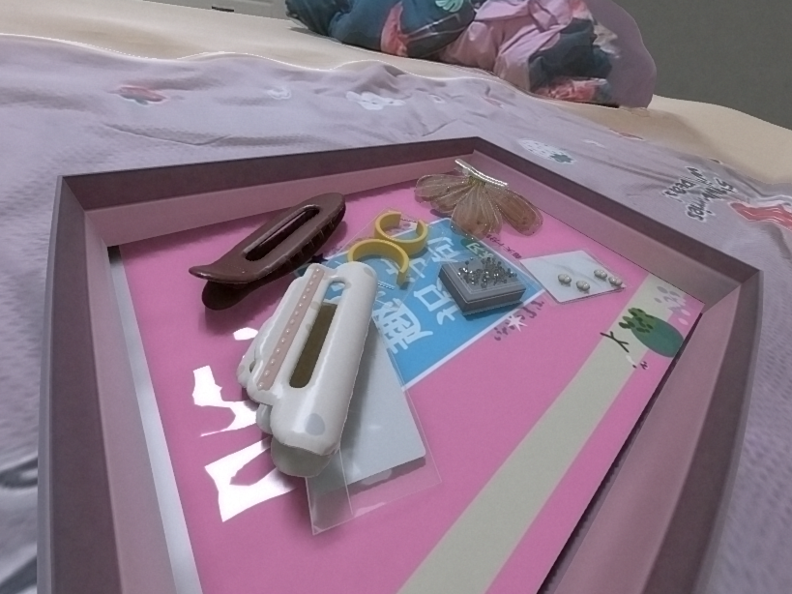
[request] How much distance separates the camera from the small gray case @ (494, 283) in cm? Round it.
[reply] 17 centimetres
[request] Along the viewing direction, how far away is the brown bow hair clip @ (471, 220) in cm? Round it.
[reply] 21 centimetres
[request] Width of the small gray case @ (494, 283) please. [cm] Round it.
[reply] 5 centimetres
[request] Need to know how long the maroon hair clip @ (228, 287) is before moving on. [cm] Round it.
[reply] 10 centimetres
